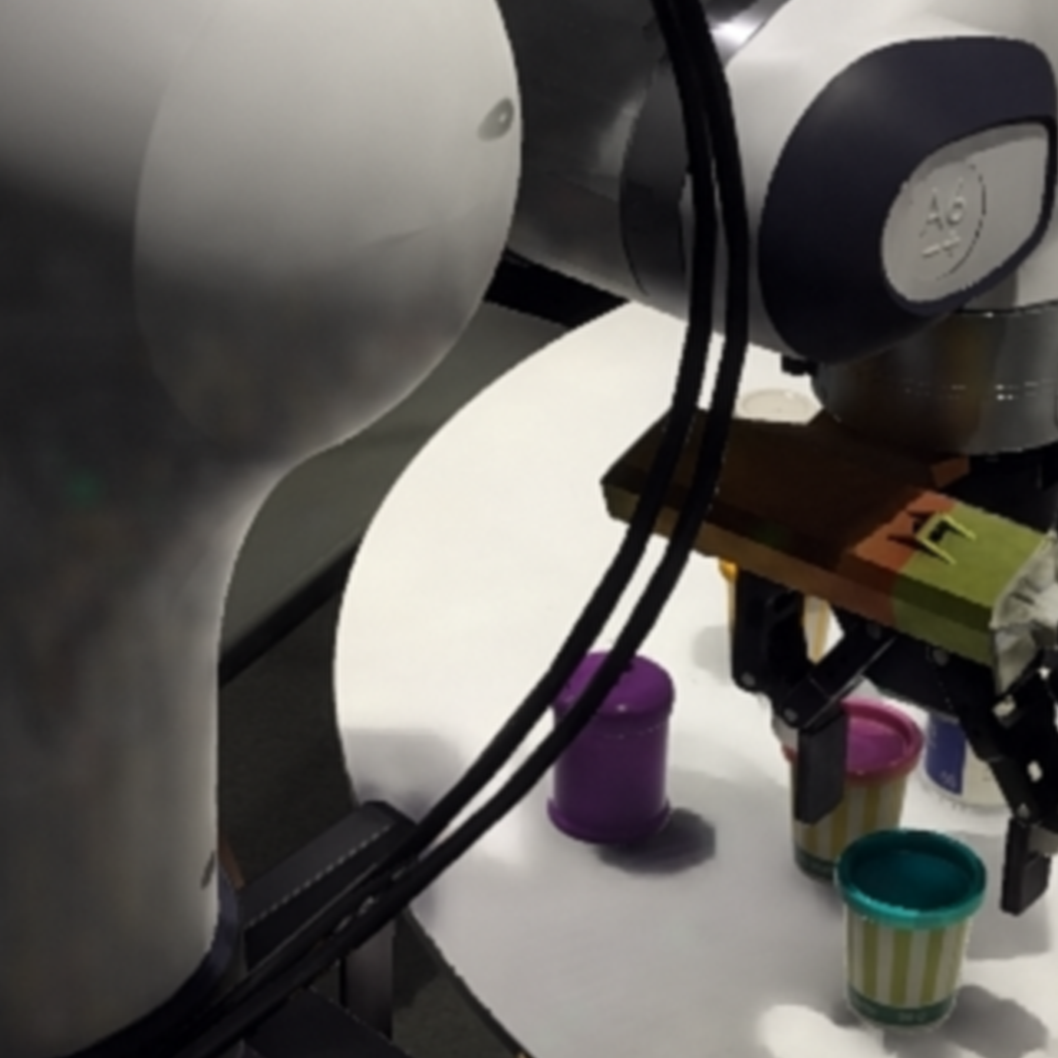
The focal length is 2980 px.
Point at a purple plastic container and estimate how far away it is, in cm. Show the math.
Pixel: (631, 779)
Edge pixels: (554, 784), (665, 780)
Size in pixels = √((665 − 554)² + (784 − 780)²) = 111 px
Actual size ≈ 4.1 cm
Depth = focal length × actual size / size in pixels = 2980 × 4.1 / 111 = 110.1 cm
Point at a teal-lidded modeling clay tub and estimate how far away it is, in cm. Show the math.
Pixel: (927, 970)
Edge pixels: (847, 966), (958, 977)
Size in pixels = √((958 − 847)² + (977 − 966)²) = 112 px
Actual size ≈ 3.8 cm
Depth = focal length × actual size / size in pixels = 2980 × 3.8 / 112 = 101.1 cm
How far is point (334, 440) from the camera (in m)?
0.50
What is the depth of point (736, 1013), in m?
1.02
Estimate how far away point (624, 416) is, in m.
1.40
